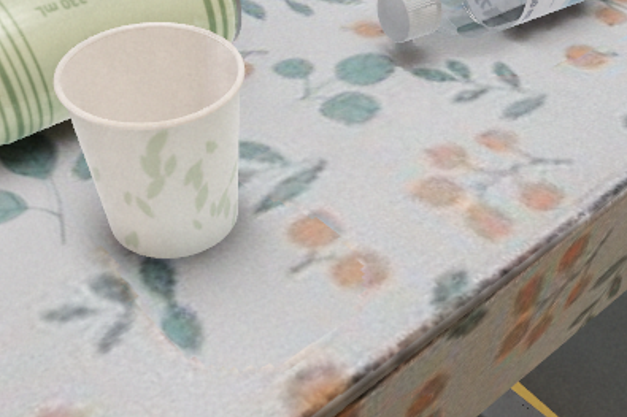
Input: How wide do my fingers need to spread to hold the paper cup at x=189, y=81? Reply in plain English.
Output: roughly 0.058 meters
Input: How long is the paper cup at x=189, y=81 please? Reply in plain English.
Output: It's about 0.095 meters long.
